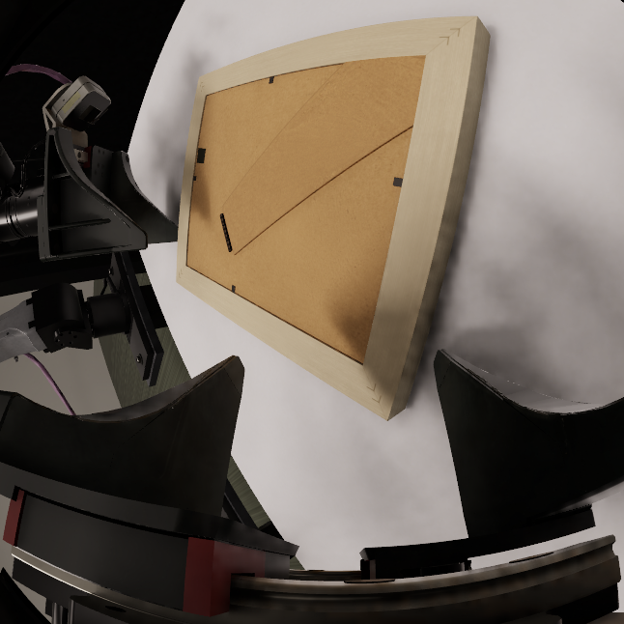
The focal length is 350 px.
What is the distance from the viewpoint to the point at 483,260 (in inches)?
5.34

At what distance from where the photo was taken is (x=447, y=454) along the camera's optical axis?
6.31 inches

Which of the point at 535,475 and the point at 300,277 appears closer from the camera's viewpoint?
the point at 535,475

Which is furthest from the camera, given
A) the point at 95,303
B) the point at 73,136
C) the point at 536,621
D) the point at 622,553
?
the point at 95,303

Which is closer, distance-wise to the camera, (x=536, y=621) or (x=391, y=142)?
(x=536, y=621)

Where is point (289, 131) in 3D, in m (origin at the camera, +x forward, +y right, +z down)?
(0.182, -0.014, -0.104)

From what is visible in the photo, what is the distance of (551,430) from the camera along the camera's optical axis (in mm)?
56

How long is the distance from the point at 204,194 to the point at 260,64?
0.112 meters

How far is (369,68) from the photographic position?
13.8 cm

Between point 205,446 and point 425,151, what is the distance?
0.142m

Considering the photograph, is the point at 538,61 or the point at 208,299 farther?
the point at 208,299

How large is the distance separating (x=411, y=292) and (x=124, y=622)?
0.471ft

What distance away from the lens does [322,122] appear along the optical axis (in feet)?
0.538

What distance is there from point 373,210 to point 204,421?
4.51 inches

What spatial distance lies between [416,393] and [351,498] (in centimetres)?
10.6

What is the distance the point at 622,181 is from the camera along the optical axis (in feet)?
0.284

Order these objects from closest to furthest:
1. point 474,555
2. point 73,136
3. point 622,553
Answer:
point 474,555 → point 622,553 → point 73,136

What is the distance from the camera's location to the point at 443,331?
0.155 metres

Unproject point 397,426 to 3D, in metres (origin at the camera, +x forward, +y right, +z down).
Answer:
(0.182, 0.047, 0.064)

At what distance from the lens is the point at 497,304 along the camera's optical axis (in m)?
0.134

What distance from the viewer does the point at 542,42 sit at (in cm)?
9.3

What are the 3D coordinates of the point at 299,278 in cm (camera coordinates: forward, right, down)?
(19.5, -0.7, -1.9)

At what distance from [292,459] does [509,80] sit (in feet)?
0.933
